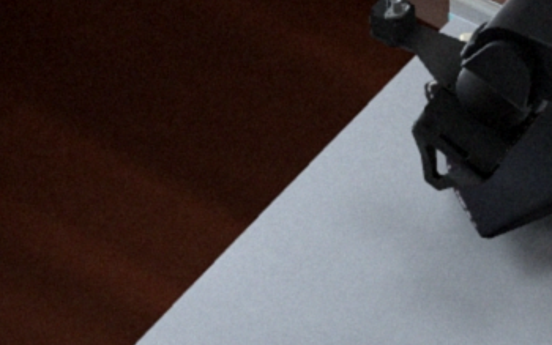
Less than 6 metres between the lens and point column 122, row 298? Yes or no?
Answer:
Yes
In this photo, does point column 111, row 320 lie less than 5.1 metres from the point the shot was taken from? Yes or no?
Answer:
Yes
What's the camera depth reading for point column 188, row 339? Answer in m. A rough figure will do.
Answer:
It's roughly 2.7 metres from the lens.
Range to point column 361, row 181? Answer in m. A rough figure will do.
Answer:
Roughly 2.8 metres from the viewpoint.
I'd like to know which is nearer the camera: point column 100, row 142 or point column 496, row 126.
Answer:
That would be point column 496, row 126.
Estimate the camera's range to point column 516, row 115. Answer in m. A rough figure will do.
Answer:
The depth is 2.5 metres.
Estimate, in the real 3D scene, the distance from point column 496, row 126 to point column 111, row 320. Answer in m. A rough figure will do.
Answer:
That's roughly 1.2 metres.
